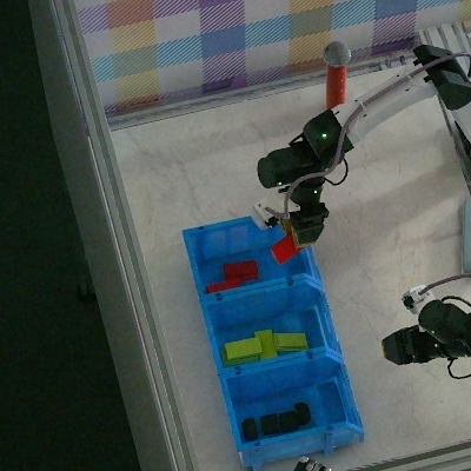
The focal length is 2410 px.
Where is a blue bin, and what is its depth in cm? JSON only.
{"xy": [302, 378], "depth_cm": 439.3}
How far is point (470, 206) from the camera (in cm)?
459.8
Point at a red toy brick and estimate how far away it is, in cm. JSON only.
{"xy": [280, 253], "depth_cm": 440.3}
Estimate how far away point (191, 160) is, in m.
4.653
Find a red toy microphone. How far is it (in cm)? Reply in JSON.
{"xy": [336, 84], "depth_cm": 459.8}
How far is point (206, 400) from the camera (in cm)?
441.4
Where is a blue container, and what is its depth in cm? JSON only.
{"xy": [258, 309], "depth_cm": 444.8}
